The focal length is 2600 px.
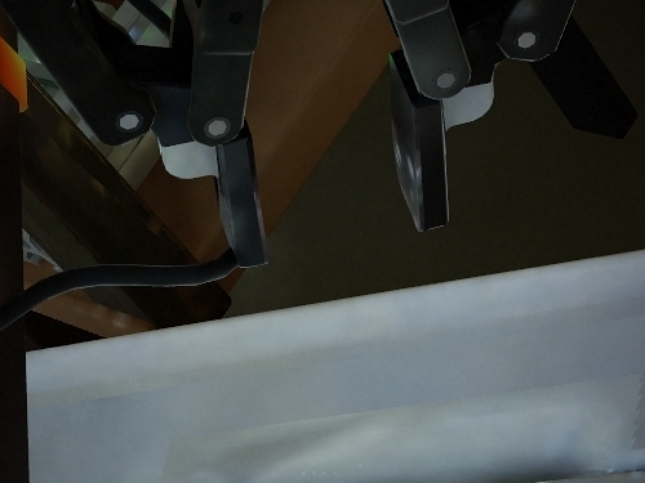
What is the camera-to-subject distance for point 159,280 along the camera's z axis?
55.6 cm

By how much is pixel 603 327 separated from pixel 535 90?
1.464 m

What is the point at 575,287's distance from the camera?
83.0 centimetres

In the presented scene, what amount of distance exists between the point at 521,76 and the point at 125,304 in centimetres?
128.0

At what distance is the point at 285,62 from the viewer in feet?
3.625

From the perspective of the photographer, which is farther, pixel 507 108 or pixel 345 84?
pixel 507 108

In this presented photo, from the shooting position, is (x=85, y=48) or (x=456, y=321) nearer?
(x=85, y=48)

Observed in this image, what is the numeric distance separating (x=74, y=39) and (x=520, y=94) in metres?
1.767

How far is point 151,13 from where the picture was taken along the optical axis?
0.686 m

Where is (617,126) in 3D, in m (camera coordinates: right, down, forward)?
(0.137, -0.053, 1.204)

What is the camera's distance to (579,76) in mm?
1179

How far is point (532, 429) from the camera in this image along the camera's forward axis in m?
0.810

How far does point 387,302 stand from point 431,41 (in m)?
0.324

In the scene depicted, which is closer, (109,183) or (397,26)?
(397,26)

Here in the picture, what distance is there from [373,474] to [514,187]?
4.548 ft

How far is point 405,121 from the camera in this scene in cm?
57.2

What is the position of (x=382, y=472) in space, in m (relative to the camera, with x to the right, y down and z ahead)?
(0.019, 0.074, 0.836)

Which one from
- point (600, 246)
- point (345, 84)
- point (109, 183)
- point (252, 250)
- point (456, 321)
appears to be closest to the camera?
point (252, 250)

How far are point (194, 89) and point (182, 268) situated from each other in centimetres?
4.3

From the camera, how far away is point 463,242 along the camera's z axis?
7.216 feet

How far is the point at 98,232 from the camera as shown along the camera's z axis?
1.012 m

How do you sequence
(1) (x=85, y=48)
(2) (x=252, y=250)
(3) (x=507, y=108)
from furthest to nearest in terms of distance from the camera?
(3) (x=507, y=108), (2) (x=252, y=250), (1) (x=85, y=48)

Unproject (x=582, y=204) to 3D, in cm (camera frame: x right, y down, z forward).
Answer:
(21.6, -3.1, 215.9)
